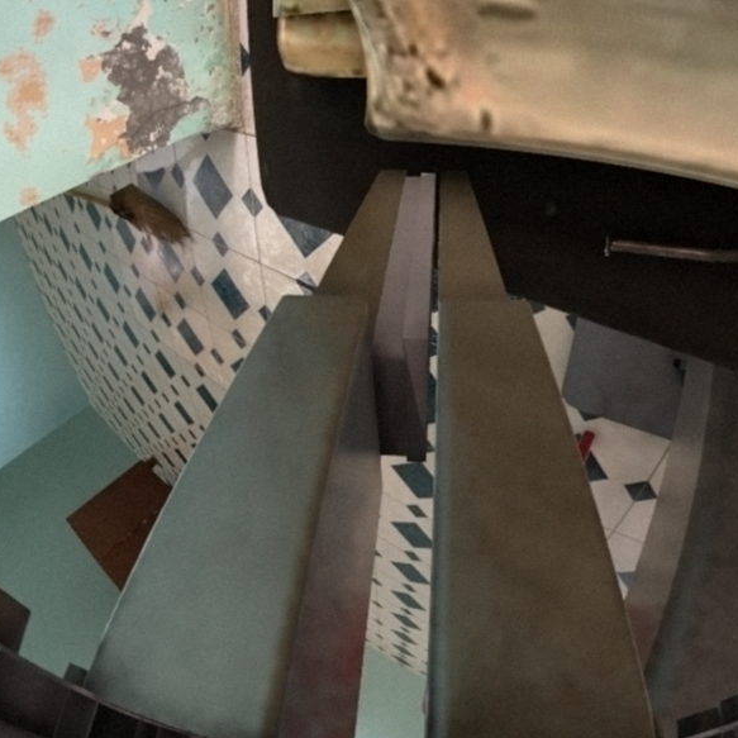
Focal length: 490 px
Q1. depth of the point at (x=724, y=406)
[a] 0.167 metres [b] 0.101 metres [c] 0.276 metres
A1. c

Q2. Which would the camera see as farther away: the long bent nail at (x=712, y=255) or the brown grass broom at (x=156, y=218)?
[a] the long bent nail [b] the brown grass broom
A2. b

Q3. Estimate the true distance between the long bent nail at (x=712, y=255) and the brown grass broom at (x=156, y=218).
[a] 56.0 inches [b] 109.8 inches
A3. a

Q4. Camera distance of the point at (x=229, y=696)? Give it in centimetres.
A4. 1.6 centimetres

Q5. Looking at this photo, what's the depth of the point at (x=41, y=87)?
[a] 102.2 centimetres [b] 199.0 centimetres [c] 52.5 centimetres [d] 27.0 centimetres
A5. c

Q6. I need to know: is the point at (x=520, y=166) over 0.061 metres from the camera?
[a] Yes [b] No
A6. a

